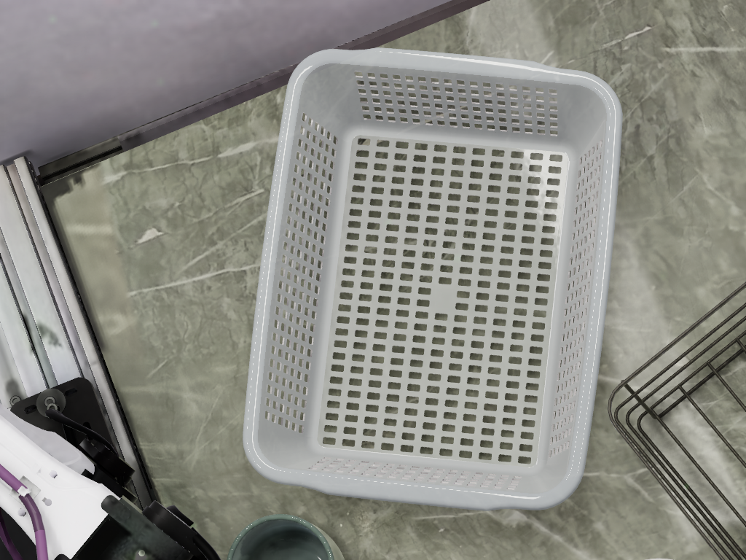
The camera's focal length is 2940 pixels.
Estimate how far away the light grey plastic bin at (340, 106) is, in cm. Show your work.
True size ≈ 35.8 cm
Edges: (409, 503), (459, 54)
Size in the image = √((459 − 409)² + (503 − 54)²) = 452 px
Distance = focal length × true size / size in the image = 2940 × 35.8 / 452 = 232.9 cm
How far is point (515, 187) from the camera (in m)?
2.402
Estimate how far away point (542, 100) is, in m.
2.420
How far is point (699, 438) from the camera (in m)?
2.352
